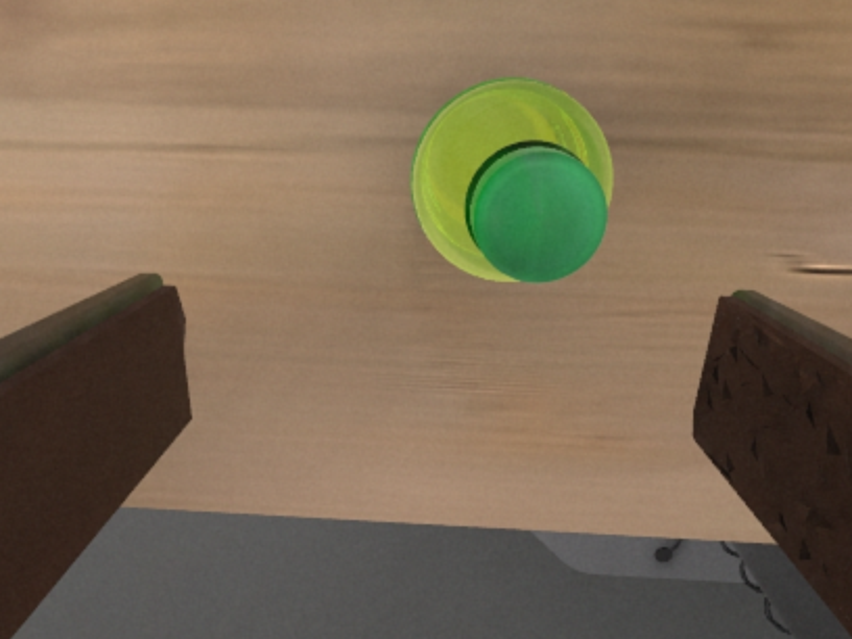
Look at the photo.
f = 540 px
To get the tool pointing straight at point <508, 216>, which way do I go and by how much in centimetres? right: 1.5 / up: 1.8
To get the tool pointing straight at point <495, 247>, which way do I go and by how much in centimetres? right: 1.2 / up: 1.1
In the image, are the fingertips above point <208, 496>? yes
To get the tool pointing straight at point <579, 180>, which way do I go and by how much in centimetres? right: 2.9 / up: 2.6
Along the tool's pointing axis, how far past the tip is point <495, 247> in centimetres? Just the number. 3.5
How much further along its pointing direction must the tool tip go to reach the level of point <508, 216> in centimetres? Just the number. 3.5
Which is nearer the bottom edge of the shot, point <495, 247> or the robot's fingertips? the robot's fingertips
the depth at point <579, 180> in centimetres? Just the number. 11.4
